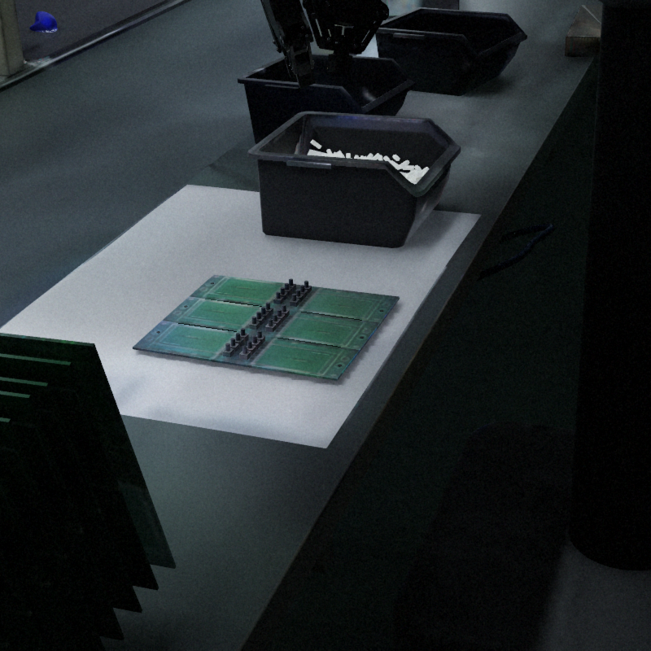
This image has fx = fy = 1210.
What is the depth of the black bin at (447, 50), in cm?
146.4
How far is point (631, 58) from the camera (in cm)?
112.8
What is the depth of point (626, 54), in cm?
113.1
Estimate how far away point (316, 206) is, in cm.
102.6
